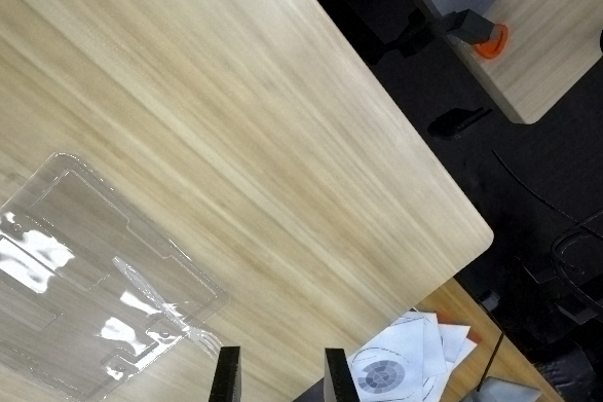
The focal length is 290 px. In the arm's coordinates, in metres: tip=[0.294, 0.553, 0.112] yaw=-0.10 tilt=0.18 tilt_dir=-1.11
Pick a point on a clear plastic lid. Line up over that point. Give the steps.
Clear plastic lid: at (62, 249)
Spot straight below the gripper: (259, 200)
Error right in the picture ≈ -0.201 m
Error up in the picture ≈ -0.043 m
Picture right, in the arm's axes = (cos(yaw), sin(yaw)) = (cos(-0.10), sin(-0.10)) = (0.995, -0.100)
Picture up, in the arm's axes = (-sin(yaw), cos(yaw)) = (0.100, 0.995)
Move = error right * picture right + error up * picture up = -0.201 * (0.995, -0.100) + (-0.043) * (0.100, 0.995) = (-0.204, -0.023) m
Goal = tip + move = (0.294, 0.553) + (-0.204, -0.023) = (0.090, 0.530) m
Distance to move = sqrt((-0.204)^2 + (-0.023)^2) = 0.205 m
Lined up before moving (within 0.02 m)? 0.205 >= 0.02, so no
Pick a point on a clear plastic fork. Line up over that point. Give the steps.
Clear plastic fork: at (146, 290)
Spot straight below the gripper: (259, 200)
Error right in the picture ≈ -0.128 m
Error up in the picture ≈ -0.099 m
Picture right, in the arm's axes = (cos(yaw), sin(yaw)) = (cos(-0.10), sin(-0.10)) = (0.995, -0.100)
Picture up, in the arm's axes = (-sin(yaw), cos(yaw)) = (0.100, 0.995)
Move = error right * picture right + error up * picture up = -0.128 * (0.995, -0.100) + (-0.099) * (0.100, 0.995) = (-0.137, -0.086) m
Goal = tip + move = (0.294, 0.553) + (-0.137, -0.086) = (0.157, 0.467) m
Distance to move = sqrt((-0.137)^2 + (-0.086)^2) = 0.162 m
Lined up before moving (within 0.02 m)? 0.162 >= 0.02, so no
